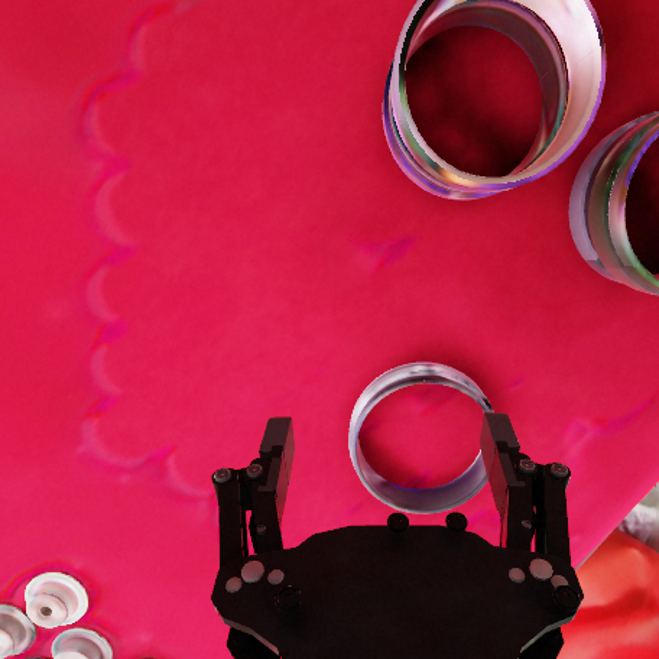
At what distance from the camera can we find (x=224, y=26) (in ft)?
0.72

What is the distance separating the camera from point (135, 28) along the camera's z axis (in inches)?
8.74

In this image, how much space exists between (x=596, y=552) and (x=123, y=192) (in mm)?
553

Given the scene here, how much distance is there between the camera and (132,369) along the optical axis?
0.820 ft

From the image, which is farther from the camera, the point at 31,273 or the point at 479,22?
the point at 31,273

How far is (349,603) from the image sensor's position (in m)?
0.11

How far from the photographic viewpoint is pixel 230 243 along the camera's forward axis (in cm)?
23.5

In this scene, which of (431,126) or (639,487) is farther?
(639,487)

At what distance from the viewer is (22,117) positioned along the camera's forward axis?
232 mm

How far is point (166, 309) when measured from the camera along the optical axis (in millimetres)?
243

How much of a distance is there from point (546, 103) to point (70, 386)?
0.26 m

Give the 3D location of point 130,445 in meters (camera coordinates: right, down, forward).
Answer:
(-0.101, 0.060, 0.258)

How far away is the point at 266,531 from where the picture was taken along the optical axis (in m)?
0.14

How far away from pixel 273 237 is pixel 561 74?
5.32 inches

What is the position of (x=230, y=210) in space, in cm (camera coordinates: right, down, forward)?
(-4.4, -5.3, 23.2)

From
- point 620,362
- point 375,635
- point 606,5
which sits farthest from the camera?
point 620,362

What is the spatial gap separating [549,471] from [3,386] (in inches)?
10.02

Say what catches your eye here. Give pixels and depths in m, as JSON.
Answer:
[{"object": "metal ring", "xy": [422, 375], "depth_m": 0.224}]
